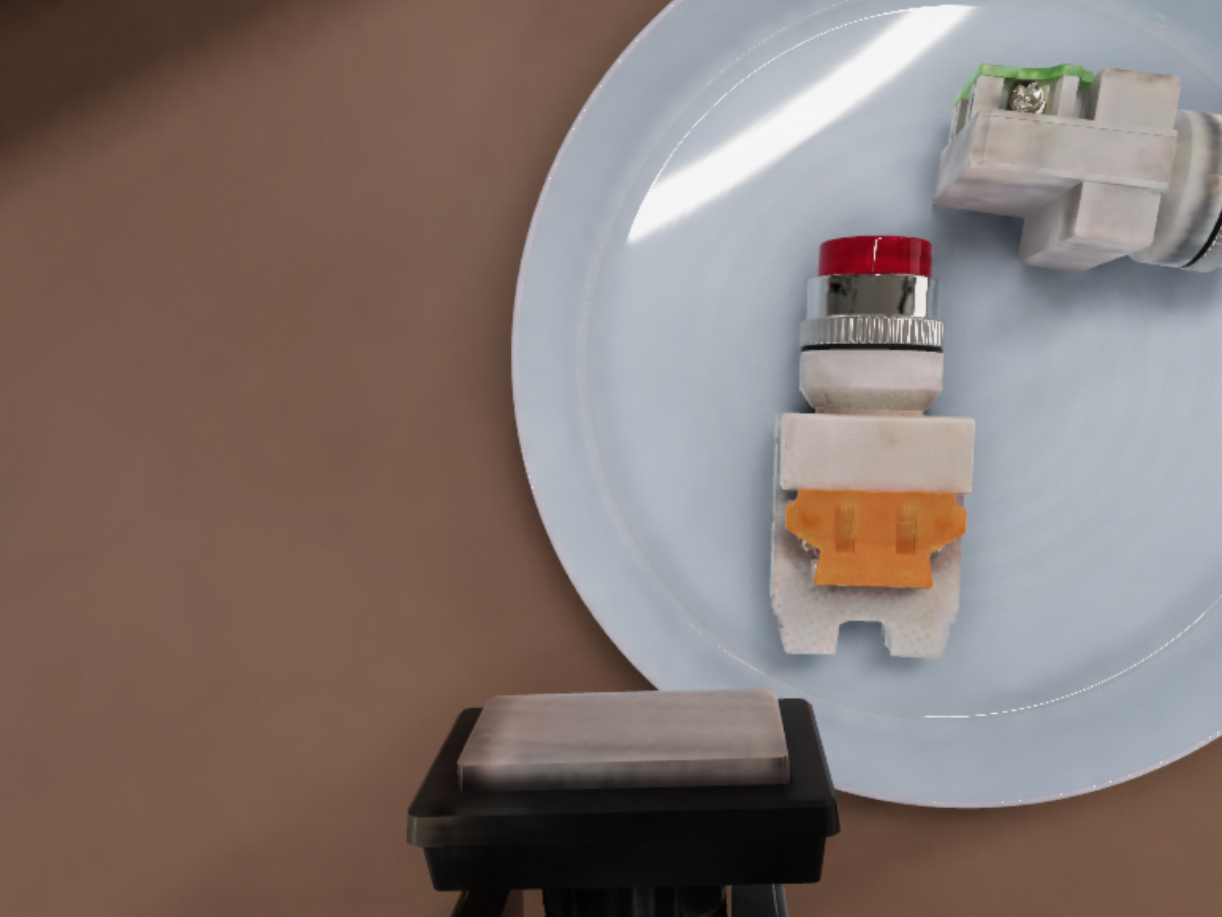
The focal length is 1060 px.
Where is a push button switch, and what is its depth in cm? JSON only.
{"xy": [1118, 163], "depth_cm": 18.7}
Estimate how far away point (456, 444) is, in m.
0.242
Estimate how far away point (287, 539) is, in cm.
24.6
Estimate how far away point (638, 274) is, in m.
0.232
